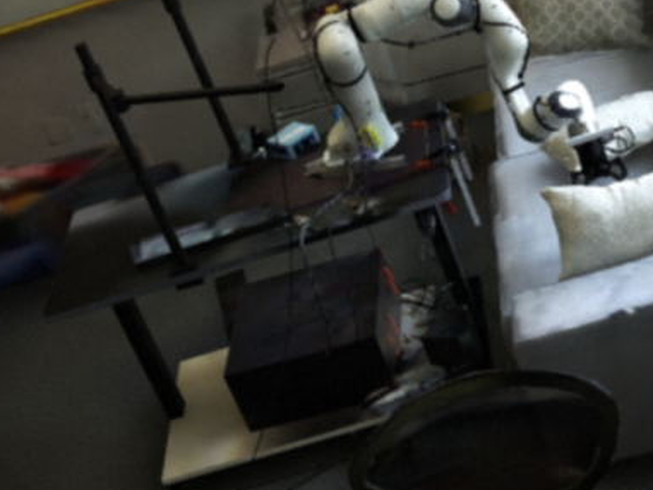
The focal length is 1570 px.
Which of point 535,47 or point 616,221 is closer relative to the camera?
point 616,221

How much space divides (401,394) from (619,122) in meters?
1.025

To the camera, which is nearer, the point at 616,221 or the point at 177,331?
the point at 616,221

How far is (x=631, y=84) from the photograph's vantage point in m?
5.110

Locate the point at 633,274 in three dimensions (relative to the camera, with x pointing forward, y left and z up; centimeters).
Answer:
(401.9, -78.9, -7.7)

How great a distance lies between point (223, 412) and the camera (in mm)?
4870

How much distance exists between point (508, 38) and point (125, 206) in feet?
4.448

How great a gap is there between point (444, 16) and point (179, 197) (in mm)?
1074

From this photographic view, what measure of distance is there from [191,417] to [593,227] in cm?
151.1

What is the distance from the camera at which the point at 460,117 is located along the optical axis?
574.1 cm

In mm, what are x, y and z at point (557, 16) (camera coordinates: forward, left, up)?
(5384, -798, 790)

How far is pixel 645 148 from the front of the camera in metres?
4.726

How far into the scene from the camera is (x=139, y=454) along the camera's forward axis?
5045 mm

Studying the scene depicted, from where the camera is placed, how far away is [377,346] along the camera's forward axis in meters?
4.528

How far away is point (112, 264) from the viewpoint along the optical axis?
4547mm

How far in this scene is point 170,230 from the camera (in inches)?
169.22

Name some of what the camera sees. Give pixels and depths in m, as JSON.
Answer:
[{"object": "blue box", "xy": [300, 139], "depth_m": 4.711}, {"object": "grey patterned cushion", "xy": [575, 9], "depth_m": 5.352}, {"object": "white cushion", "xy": [581, 218], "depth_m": 4.087}, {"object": "long grey box", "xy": [218, 235], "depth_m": 4.397}]

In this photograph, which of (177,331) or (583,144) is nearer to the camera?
(583,144)
